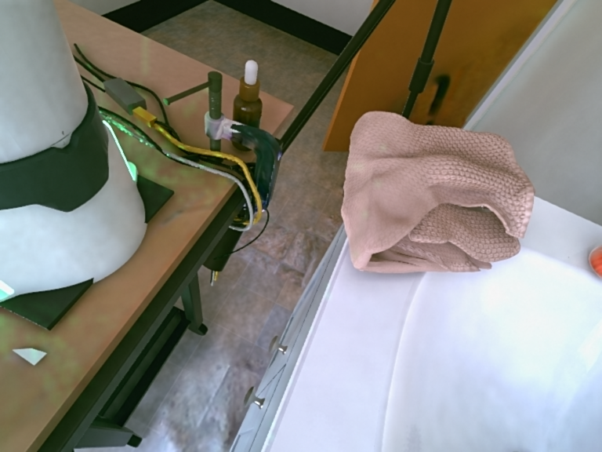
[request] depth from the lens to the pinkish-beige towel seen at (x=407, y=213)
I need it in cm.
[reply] 27.4 cm
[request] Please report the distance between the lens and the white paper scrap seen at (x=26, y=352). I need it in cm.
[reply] 24.0 cm
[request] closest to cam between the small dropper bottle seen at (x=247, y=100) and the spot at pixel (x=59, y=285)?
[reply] the spot at pixel (x=59, y=285)
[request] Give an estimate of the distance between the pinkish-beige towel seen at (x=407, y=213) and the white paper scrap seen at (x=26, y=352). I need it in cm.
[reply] 33.0 cm
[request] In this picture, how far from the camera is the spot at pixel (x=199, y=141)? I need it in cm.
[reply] 40.5 cm
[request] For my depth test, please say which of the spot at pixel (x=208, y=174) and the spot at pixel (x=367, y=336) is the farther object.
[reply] the spot at pixel (x=208, y=174)
